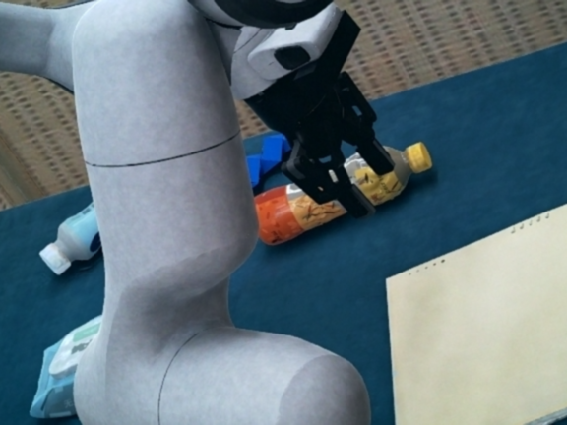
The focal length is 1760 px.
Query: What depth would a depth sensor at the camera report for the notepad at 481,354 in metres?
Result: About 1.69m.
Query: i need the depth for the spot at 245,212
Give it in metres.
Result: About 1.21m.
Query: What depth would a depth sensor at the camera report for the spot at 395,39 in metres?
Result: About 2.54m.
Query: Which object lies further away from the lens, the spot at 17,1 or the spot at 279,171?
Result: The spot at 17,1.
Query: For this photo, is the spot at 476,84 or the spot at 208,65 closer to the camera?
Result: The spot at 208,65.
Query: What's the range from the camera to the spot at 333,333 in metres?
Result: About 1.84m.
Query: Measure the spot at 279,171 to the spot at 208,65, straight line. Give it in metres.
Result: About 0.95m.
